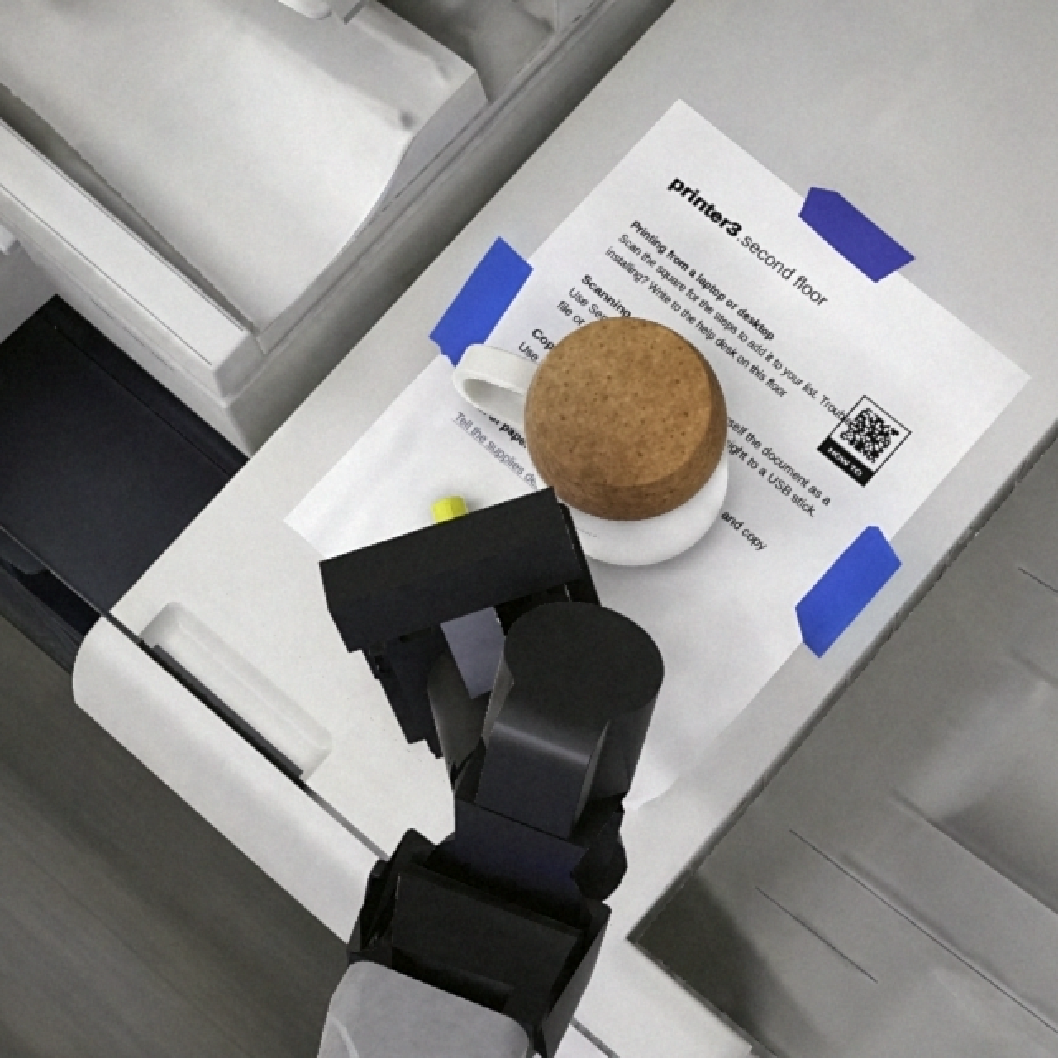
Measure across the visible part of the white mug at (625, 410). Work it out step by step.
Actual size ≈ 8.9 cm
Endpoints: (535, 481), (700, 352)
Apparent size = √((700 − 535)² + (481 − 352)²) = 209 px
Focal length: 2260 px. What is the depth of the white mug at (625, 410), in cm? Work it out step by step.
Depth = focal length × actual size / apparent size = 2260 × 8.9 / 209 = 96.2 cm
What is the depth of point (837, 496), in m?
1.040
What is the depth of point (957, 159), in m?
1.082
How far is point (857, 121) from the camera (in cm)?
108.7
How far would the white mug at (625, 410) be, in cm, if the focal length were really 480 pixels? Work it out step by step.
Depth = focal length × actual size / apparent size = 480 × 8.9 / 209 = 20.4 cm
